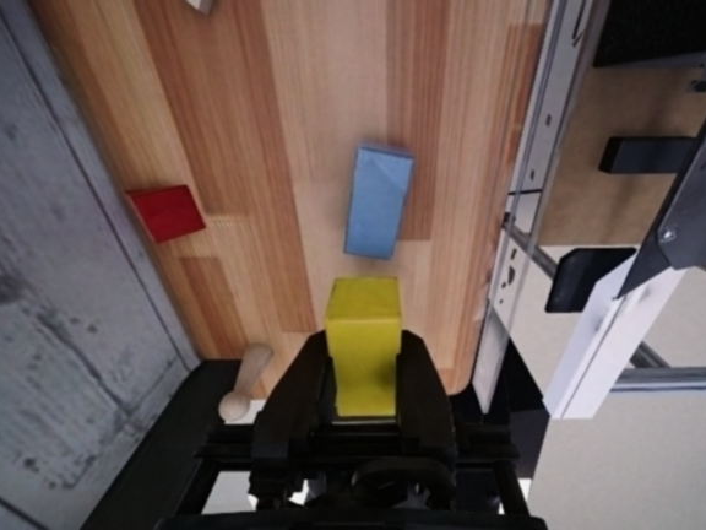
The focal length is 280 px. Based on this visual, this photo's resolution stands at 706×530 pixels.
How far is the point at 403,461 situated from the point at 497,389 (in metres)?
0.358

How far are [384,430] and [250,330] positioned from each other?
0.182m

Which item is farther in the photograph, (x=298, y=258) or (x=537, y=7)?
(x=298, y=258)

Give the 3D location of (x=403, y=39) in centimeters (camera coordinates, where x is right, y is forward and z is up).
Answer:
(2.7, 13.9, 11.3)

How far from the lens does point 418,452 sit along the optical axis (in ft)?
0.260

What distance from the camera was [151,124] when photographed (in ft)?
0.570

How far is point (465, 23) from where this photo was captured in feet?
0.436

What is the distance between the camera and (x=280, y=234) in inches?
7.91

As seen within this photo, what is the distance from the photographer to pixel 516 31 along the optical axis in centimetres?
13.1

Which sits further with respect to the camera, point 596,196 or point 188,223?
point 596,196

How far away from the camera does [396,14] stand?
135 millimetres

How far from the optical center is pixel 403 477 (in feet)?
0.236

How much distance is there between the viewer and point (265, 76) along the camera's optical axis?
15.5cm

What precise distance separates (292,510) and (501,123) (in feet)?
0.627

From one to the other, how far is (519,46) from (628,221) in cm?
62.8

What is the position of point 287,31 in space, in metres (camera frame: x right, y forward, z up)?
(-0.030, 0.144, 0.115)

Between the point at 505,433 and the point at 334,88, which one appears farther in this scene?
the point at 334,88
